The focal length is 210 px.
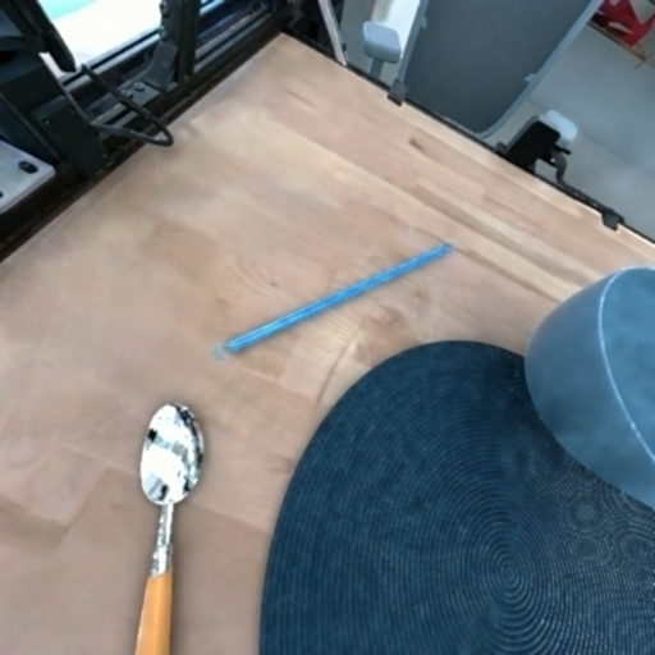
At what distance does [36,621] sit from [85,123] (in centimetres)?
33.1

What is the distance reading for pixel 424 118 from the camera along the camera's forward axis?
0.335m

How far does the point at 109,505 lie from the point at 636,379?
439 mm

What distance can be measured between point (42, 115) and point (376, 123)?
345 millimetres

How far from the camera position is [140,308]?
6.82 inches

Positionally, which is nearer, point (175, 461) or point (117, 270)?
point (175, 461)

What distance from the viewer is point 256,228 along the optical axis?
217 millimetres

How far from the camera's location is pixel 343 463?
0.549 ft

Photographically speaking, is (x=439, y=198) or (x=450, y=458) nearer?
(x=450, y=458)

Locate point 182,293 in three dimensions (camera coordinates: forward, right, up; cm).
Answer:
(18.3, -12.5, 2.9)

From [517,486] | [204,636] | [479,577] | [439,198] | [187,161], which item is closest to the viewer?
[204,636]

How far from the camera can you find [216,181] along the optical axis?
0.223 m

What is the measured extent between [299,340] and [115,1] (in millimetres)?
504

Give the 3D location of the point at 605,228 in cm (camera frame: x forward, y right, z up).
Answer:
(35.1, 45.9, 16.4)

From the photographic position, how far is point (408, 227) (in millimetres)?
261

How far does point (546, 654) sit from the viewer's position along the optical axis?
15.9 centimetres

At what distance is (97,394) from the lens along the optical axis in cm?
15.2
